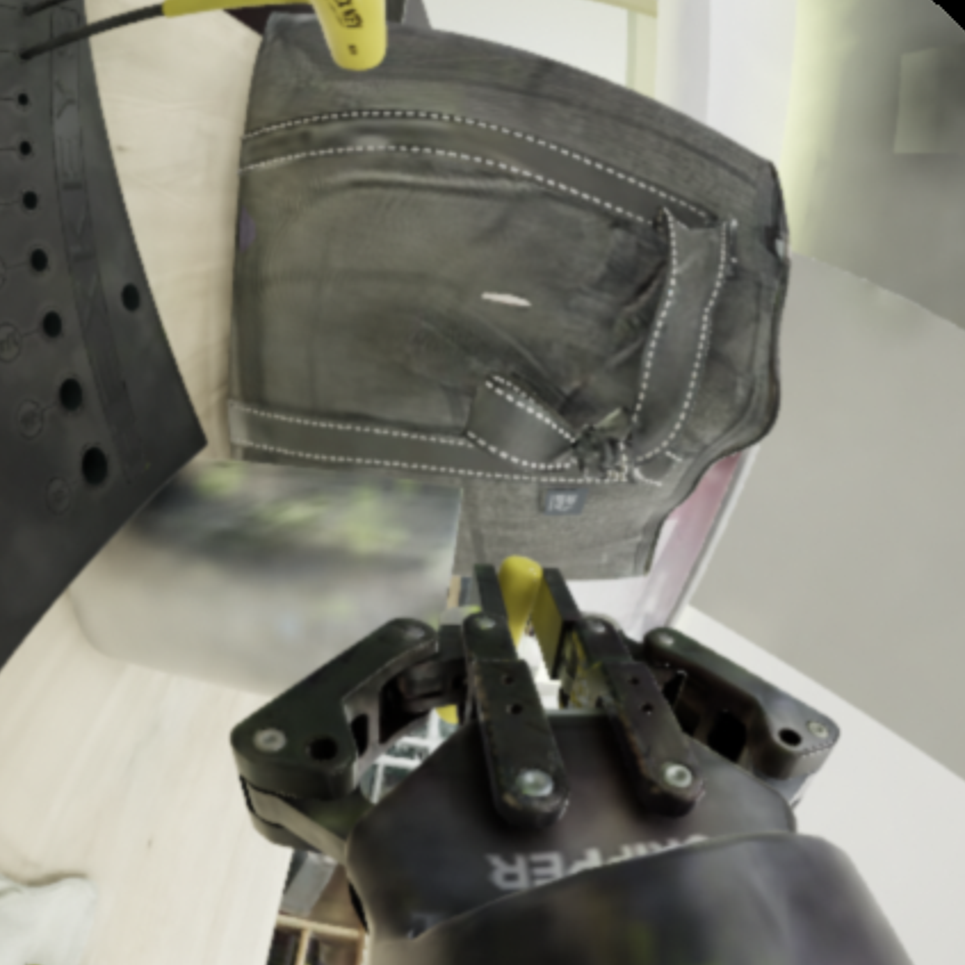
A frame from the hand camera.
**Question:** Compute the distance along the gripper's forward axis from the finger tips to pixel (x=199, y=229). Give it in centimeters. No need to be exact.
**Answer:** About 10 centimeters, forward only.

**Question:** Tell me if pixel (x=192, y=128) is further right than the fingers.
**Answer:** No.

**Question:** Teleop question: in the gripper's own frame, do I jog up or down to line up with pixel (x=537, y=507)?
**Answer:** Move down.

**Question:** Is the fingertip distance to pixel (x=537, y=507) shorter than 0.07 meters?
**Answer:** No.

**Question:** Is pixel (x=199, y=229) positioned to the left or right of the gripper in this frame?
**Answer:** I'm going with left.

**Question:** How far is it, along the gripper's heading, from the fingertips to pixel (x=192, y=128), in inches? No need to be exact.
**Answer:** Roughly 3 inches.

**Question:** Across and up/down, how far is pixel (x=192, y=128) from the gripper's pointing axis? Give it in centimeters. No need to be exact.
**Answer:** You'd move 14 centimeters to the left and 21 centimeters up.

